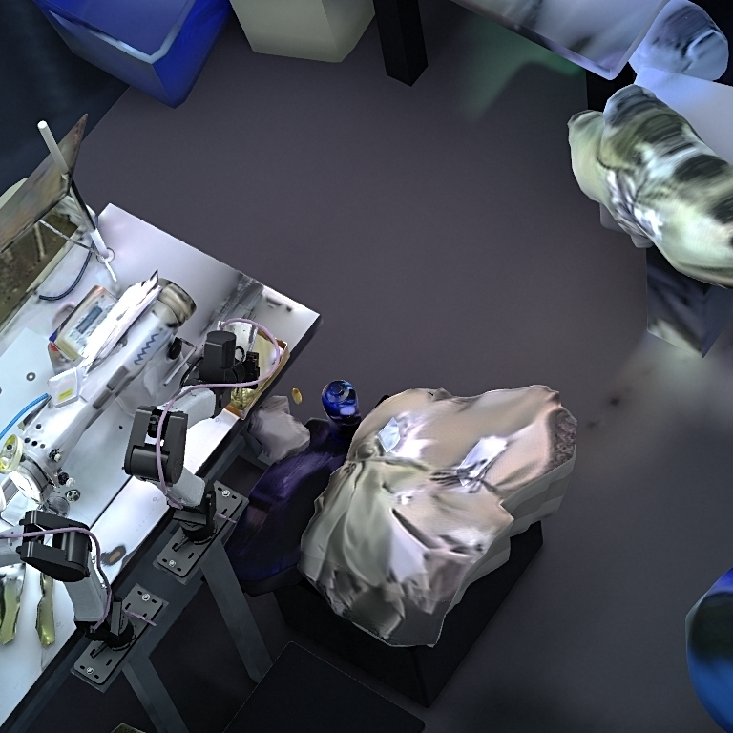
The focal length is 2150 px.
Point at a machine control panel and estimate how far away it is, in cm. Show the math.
Location: (86, 324)
Opposite edges: (62, 355), (113, 295)
Apparent size = √((113 - 62)² + (355 - 295)²) = 79 px
Physical size ≈ 15.4 cm
Depth = focal length · physical size / apparent size = 2150 · 15.4 / 79 = 419.1 cm
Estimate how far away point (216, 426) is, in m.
4.310
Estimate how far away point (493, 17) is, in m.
4.817
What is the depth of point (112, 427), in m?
4.337
